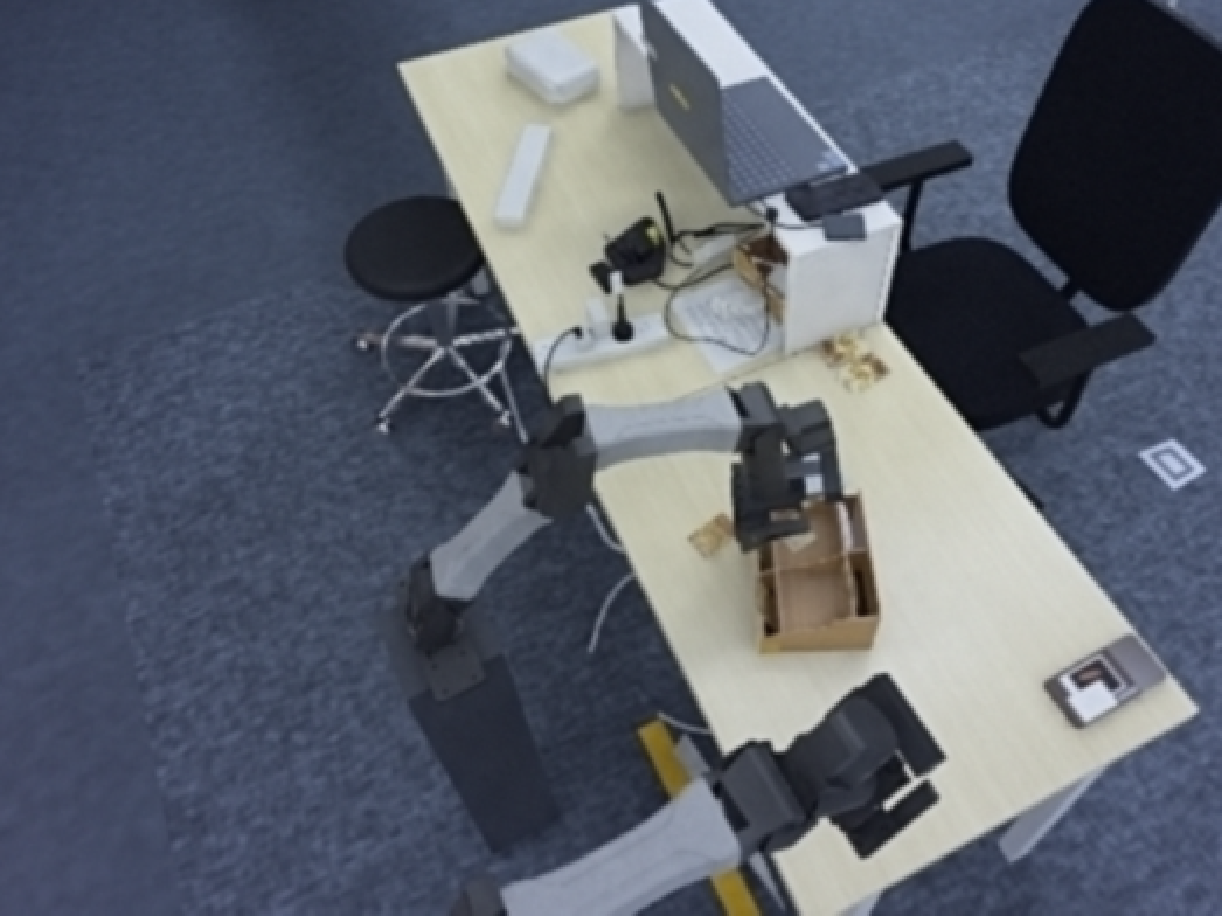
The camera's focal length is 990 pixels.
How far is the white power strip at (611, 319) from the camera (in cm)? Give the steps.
True size ≈ 14.6 cm
Opposite edges: (584, 303), (656, 346)
Apparent size = √((656 − 584)² + (346 − 303)²) = 84 px
Depth = focal length × true size ÷ apparent size = 990 × 14.6 ÷ 84 = 172.1 cm
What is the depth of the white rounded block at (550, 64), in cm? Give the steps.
True size ≈ 19.9 cm
Opposite edges: (521, 41), (586, 93)
Apparent size = √((586 − 521)² + (93 − 41)²) = 83 px
Depth = focal length × true size ÷ apparent size = 990 × 19.9 ÷ 83 = 237.4 cm
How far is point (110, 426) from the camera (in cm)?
255.1
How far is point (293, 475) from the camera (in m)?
2.45
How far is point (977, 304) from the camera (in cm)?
216.7
